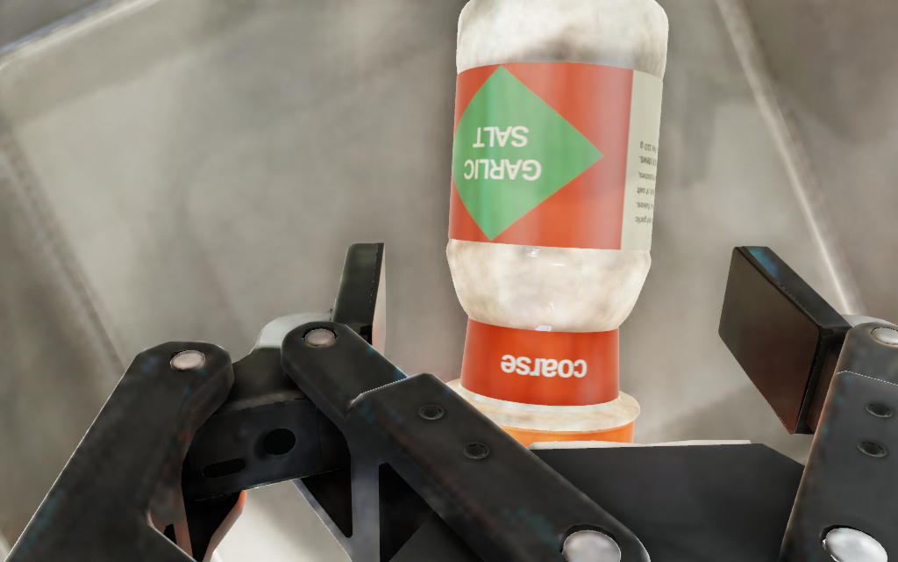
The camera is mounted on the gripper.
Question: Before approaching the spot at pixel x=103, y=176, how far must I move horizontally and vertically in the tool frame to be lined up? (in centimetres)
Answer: left 10.5, up 1.3

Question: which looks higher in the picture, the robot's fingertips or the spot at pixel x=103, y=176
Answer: the spot at pixel x=103, y=176

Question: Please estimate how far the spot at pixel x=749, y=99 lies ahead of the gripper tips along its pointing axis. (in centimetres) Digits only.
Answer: 3.8

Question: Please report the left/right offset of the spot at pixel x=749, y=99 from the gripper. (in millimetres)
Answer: right 54

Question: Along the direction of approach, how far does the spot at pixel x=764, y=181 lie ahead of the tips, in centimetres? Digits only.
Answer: 3.1

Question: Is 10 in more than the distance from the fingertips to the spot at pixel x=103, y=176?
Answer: yes

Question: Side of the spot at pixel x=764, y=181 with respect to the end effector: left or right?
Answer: right

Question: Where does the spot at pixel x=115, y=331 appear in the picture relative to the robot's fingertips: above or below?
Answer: below

